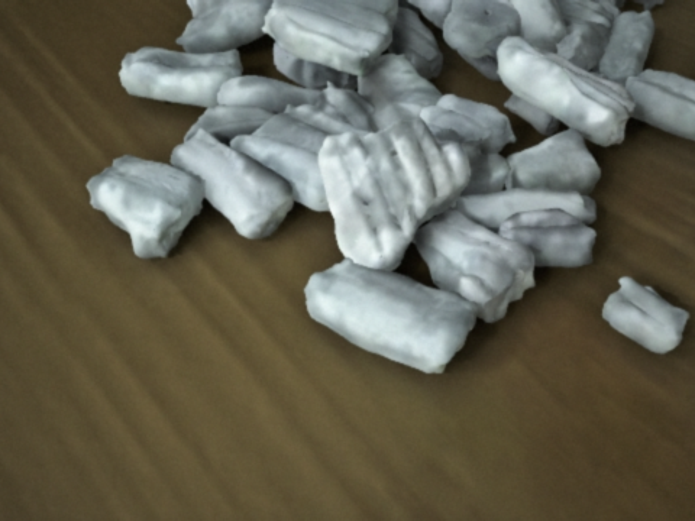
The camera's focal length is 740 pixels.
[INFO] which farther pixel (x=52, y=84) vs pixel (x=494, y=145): pixel (x=52, y=84)
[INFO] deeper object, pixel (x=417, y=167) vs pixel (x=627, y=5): pixel (x=627, y=5)
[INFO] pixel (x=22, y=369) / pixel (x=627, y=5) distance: 7.6 inches
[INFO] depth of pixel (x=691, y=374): 5.3 inches
